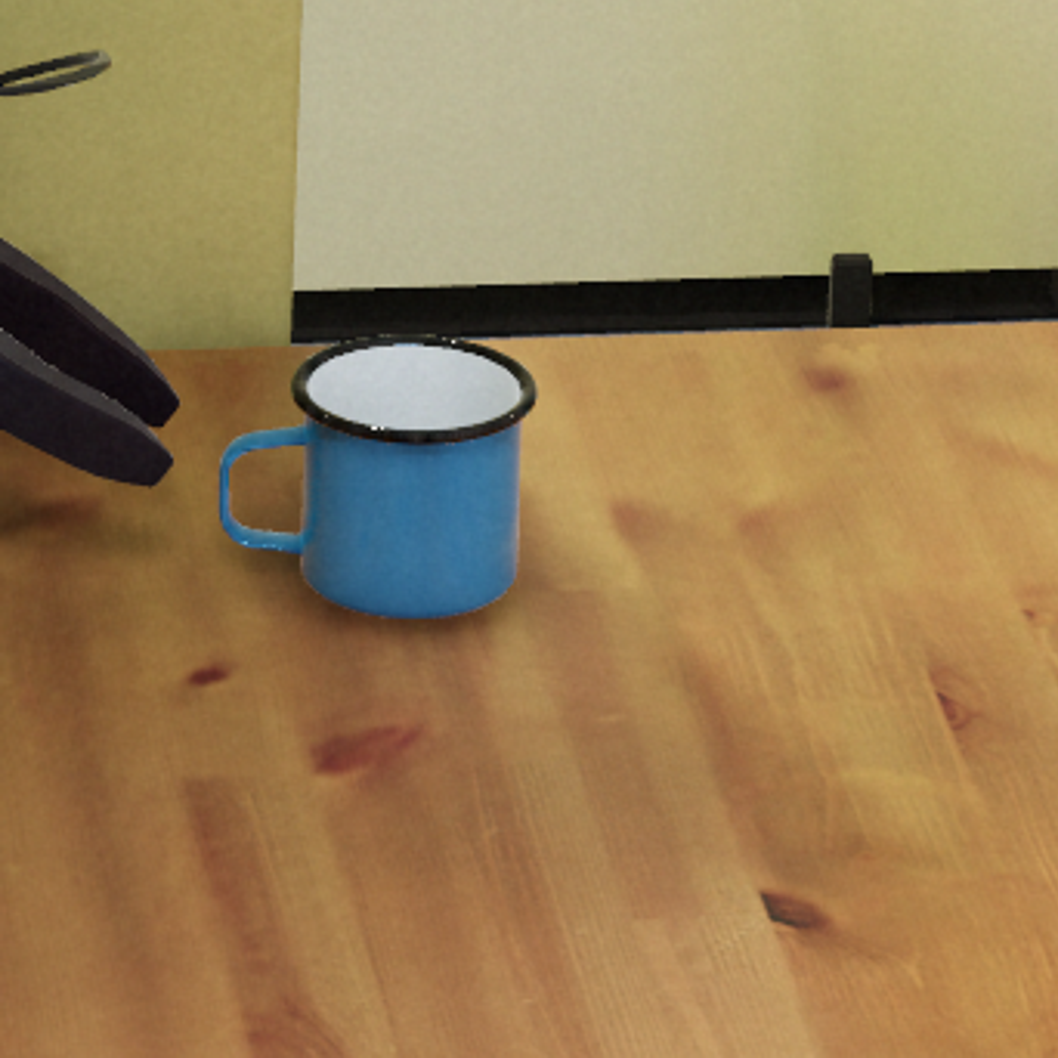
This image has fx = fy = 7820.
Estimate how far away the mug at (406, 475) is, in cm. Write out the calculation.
True span ~ 11.0 cm
Endpoints: (223, 454), (518, 489)
Apparent span = sqrt((518 - 223)**2 + (489 - 454)**2) = 297 px
Depth = focal length * true span / apparent span = 7820 * 11.0 / 297 = 289.6 cm
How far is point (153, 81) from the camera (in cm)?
308.6
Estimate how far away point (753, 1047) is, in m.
2.612
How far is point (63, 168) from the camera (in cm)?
309.1
